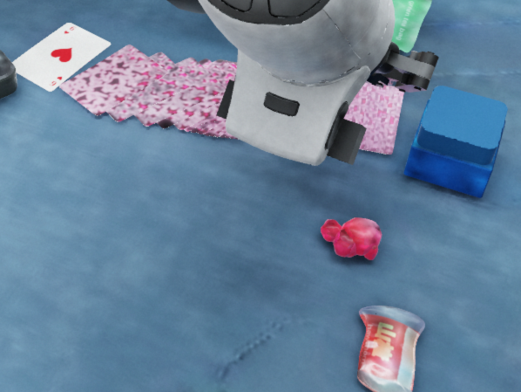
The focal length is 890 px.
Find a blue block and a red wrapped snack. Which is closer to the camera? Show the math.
Blue block: pixel (443, 151), depth: about 69.2 cm
Red wrapped snack: pixel (390, 374), depth: about 59.0 cm
Comparison: 59.0 < 69.2
Closer: red wrapped snack
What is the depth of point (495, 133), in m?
0.683
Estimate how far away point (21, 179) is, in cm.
73.2
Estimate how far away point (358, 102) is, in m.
0.784
